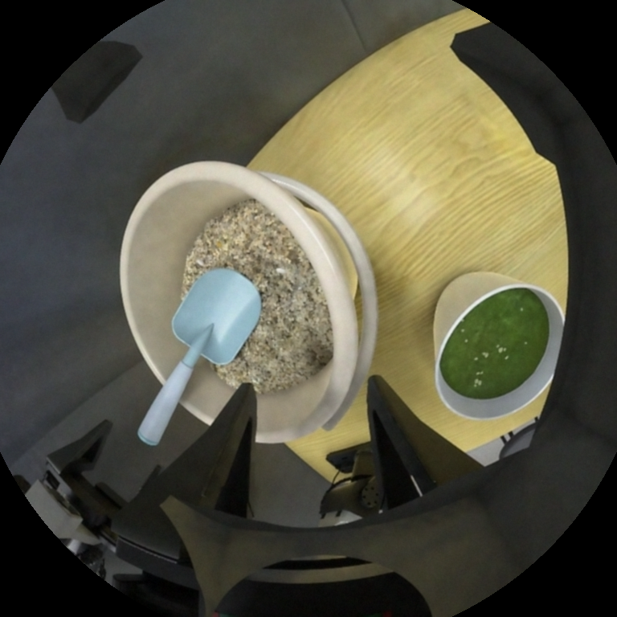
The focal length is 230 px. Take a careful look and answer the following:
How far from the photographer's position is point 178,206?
15.9 cm

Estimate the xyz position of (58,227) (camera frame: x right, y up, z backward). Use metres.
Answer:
(-0.252, 0.081, -0.128)

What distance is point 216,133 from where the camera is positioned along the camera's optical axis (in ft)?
0.647

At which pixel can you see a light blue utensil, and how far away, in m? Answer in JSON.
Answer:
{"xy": [212, 333], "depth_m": 0.221}

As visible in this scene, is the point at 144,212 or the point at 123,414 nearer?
the point at 144,212

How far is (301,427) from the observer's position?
15.0 centimetres

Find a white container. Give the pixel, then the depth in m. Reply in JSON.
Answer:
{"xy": [510, 337], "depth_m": 0.154}

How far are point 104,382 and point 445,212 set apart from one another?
20.68 inches

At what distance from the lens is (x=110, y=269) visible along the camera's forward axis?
0.255 m

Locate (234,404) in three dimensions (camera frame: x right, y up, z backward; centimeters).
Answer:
(-2.8, -3.6, -8.1)

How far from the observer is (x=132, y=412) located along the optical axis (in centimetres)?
27.0

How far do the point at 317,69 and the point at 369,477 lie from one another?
1.836 feet

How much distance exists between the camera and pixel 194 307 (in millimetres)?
210

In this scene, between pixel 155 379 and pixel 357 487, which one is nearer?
pixel 357 487

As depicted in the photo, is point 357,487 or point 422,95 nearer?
point 422,95

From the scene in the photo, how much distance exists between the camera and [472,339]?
167 mm

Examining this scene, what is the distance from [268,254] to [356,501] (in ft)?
1.113

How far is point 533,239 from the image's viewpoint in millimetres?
180

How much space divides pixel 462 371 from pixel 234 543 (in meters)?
0.229
